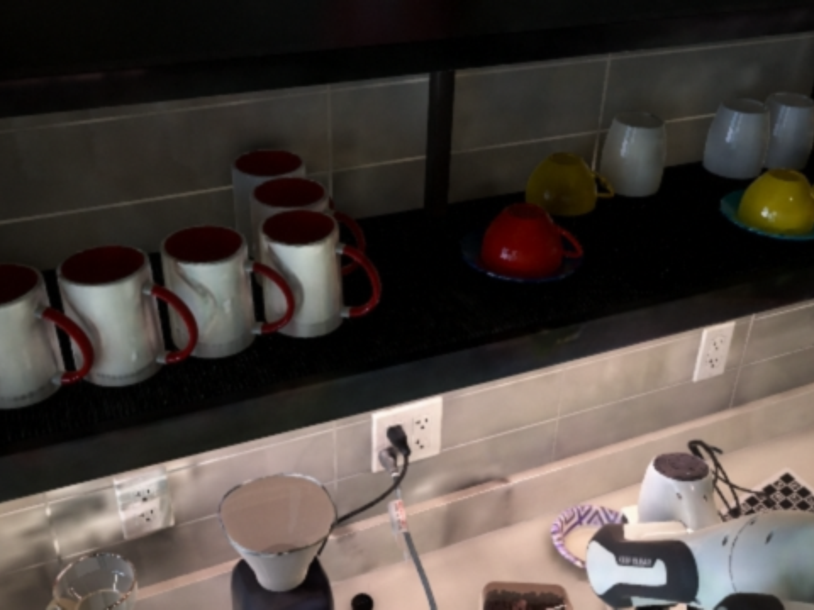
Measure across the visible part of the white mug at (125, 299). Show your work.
Actual size ≈ 13.0 cm
Endpoints: (109, 245), (148, 377)
Apparent size = √((148 - 109)² + (377 - 245)²) = 138 px
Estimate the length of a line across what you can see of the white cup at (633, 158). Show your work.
Actual size ≈ 11.6 cm
Endpoints: (633, 111), (633, 196)
Apparent size = 196 - 111 = 85 px
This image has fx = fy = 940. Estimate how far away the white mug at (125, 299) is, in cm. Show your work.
Depth = focal length × actual size / apparent size = 940 × 13.0 / 138 = 88.6 cm
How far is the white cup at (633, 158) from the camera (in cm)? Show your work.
Depth = focal length × actual size / apparent size = 940 × 11.6 / 85 = 128.3 cm
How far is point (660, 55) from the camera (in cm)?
131.8
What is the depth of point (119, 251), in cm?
89.4
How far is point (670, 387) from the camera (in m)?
1.70
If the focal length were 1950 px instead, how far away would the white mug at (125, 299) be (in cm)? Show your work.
Depth = focal length × actual size / apparent size = 1950 × 13.0 / 138 = 183.7 cm
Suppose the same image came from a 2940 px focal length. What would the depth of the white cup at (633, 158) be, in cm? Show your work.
Depth = focal length × actual size / apparent size = 2940 × 11.6 / 85 = 401.2 cm
